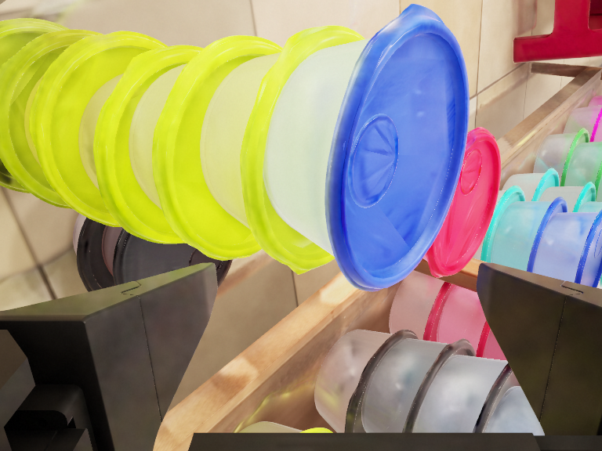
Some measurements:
Distance of the spot at (69, 423) from camera < 140mm? Yes or no?
Answer:
yes
What's the z-distance of the spot at (166, 296) from the camera in millimeters? Digits only.
Answer:
133
How far off is the spot at (166, 296) from the spot at (126, 265) in millimeters? Digits only.
Answer:
393
Is distance camera to the spot at (418, 106) smaller than 500mm? Yes or no?
Answer:
yes
What's the distance from my viewpoint to the spot at (247, 164) in millimeters? Digits only.
Answer:
260
how far is the spot at (487, 265) from the spot at (69, 423) in real life
I need it in millimeters. Digits only.
Answer:
120
What's the z-distance of the spot at (126, 265) from the camera in millimeters? Digits only.
Answer:
504
I'd like to know which is nearer the camera: the spot at (487, 265) or the spot at (1, 90).
Answer:
spot at (487, 265)
